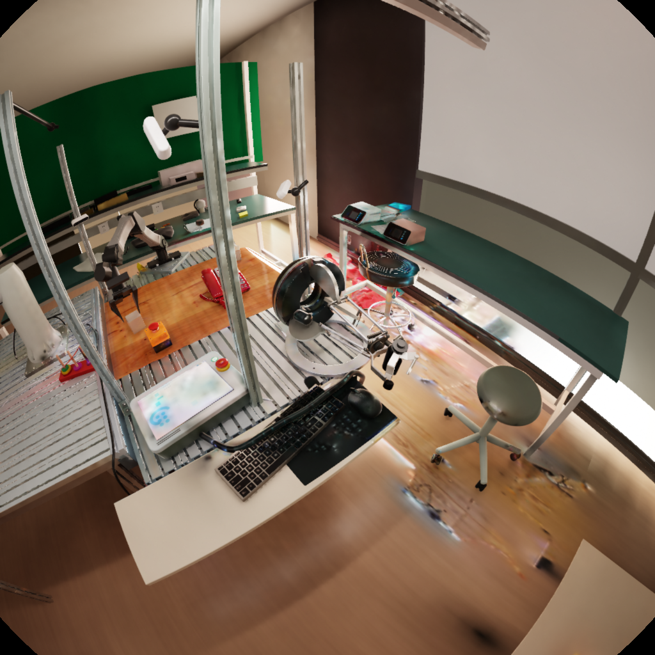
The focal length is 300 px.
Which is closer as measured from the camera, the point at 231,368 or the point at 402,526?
the point at 231,368

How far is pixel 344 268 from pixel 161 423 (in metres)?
1.722

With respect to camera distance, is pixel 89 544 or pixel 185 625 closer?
pixel 185 625

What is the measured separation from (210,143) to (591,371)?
142.7 cm

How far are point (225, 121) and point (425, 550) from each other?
3.161m

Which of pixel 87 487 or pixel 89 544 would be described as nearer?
pixel 89 544

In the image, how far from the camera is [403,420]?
158.9 centimetres

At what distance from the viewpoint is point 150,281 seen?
1336 millimetres

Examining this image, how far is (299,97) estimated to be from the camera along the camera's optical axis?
0.695 m

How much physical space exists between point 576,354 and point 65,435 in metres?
1.797

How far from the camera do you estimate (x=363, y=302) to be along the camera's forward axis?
7.853 feet

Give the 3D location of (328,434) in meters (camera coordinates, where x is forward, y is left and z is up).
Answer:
(0.721, -0.002, -0.268)

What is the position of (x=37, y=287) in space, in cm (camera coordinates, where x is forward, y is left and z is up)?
(142.4, 206.5, 28.5)

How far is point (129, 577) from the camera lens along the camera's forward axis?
838mm

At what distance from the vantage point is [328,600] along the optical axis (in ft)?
2.876

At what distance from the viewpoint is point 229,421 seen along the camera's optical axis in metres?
0.749

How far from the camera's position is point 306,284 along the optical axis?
88.2 cm

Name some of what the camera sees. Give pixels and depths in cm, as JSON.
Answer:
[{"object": "robot teach pendant", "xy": [162, 404], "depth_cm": 72.2}, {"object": "emergency stop button box", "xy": [160, 339], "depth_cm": 92.9}, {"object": "mouse", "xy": [367, 409], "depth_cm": 74.5}, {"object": "instrument", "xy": [367, 216], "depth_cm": 178.8}]
